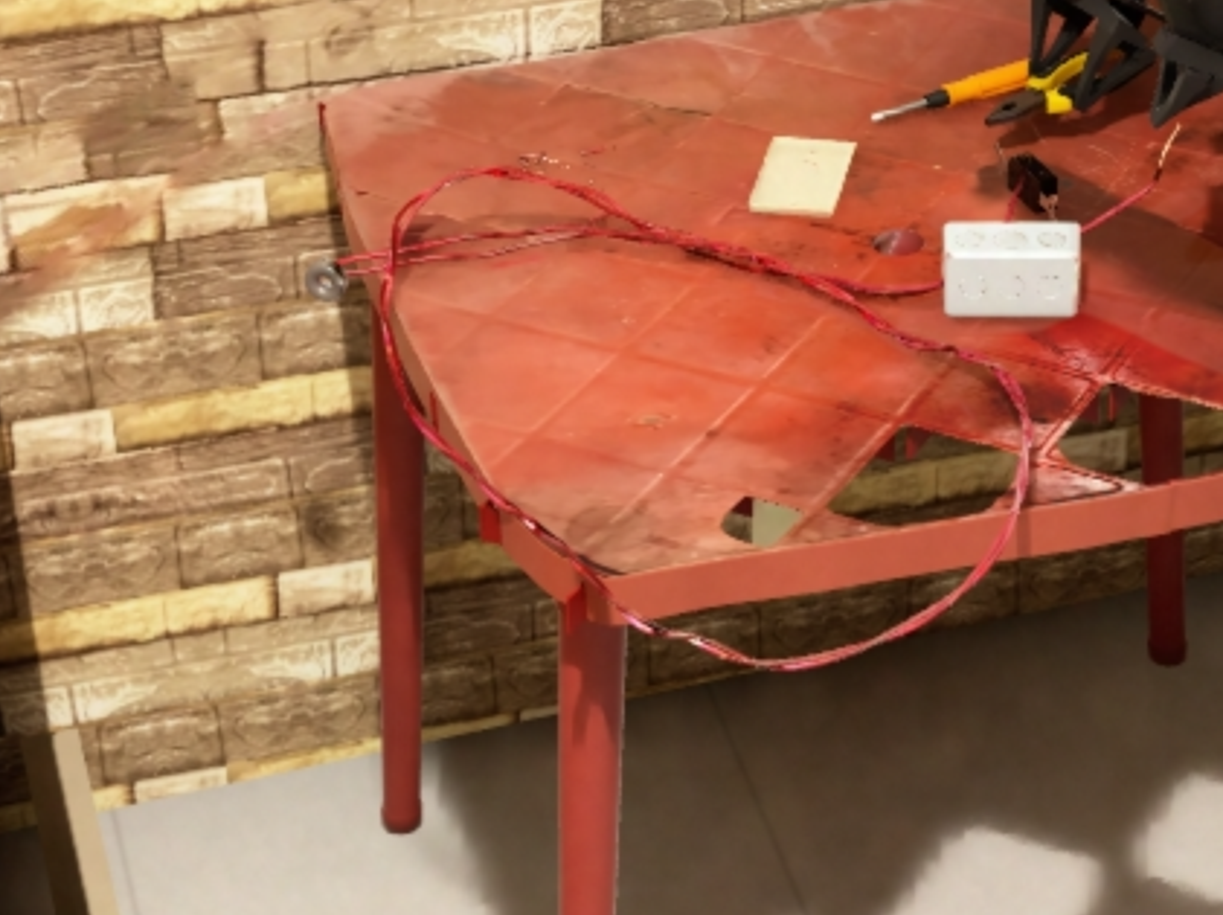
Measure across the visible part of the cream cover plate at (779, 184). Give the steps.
Physical size ≈ 7.3 cm
Edge pixels: (758, 173), (844, 180)
Size in the image = √((844 - 758)² + (180 - 173)²) = 86 px
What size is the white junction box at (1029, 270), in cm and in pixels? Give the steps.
Physical size ≈ 10.4 cm
Edge pixels: (944, 270), (1077, 270)
Size in the image = 1077 - 944 = 133 px
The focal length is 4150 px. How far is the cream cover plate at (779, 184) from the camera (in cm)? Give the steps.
Depth = focal length · physical size / size in the image = 4150 · 7.3 / 86 = 352.3 cm
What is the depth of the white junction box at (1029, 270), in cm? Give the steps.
Depth = focal length · physical size / size in the image = 4150 · 10.4 / 133 = 324.5 cm
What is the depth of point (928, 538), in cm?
305.8
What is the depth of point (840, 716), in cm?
408.8
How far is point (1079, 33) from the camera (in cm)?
350.3
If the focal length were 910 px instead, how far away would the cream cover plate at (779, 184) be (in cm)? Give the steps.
Depth = focal length · physical size / size in the image = 910 · 7.3 / 86 = 77.2 cm
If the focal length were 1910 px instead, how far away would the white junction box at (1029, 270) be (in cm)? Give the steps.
Depth = focal length · physical size / size in the image = 1910 · 10.4 / 133 = 149.4 cm
